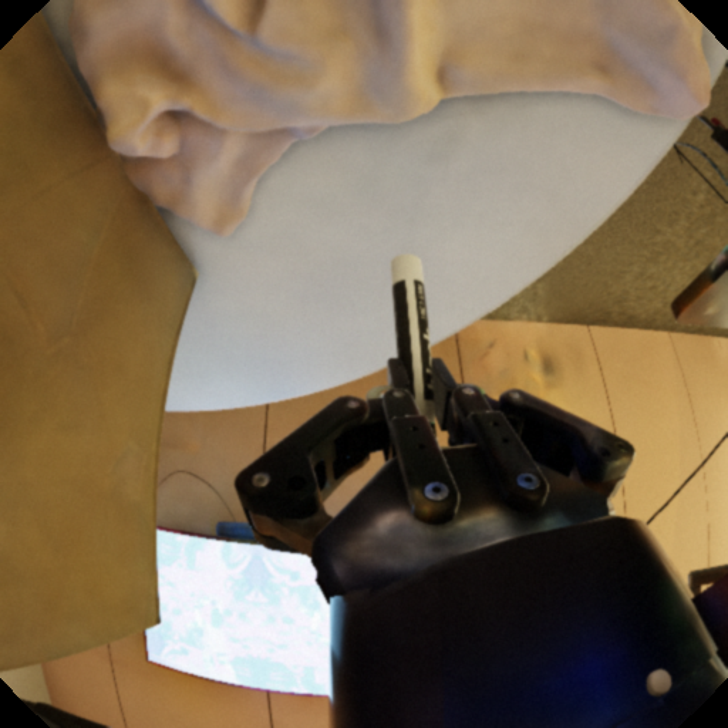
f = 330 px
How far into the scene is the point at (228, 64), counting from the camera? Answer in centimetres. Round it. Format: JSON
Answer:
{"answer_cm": 9}
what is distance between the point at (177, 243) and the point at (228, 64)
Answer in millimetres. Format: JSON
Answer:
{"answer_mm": 145}
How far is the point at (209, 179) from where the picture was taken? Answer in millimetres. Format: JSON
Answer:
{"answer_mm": 155}
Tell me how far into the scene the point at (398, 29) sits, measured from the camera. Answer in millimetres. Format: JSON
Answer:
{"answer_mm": 74}
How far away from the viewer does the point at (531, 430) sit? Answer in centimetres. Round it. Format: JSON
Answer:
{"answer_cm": 12}
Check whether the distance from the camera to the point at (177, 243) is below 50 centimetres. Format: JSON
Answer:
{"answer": true}
